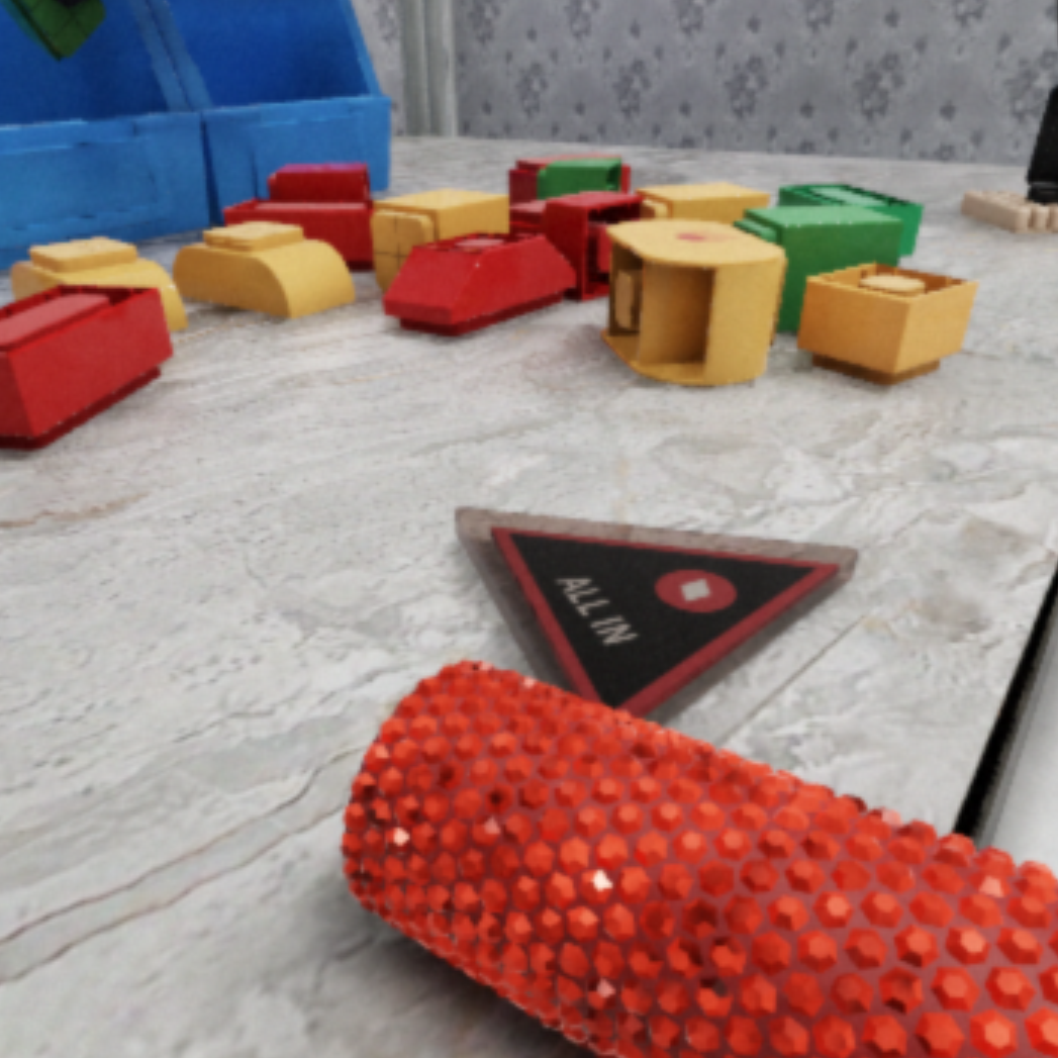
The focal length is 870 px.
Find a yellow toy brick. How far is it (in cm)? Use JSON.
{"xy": [222, 256], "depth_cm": 30.6}
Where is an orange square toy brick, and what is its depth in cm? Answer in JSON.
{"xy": [838, 325], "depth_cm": 23.7}
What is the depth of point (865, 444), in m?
0.20
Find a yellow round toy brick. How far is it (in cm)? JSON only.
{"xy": [671, 277], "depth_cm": 23.4}
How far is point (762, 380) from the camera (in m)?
0.24
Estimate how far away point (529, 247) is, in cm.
28.6
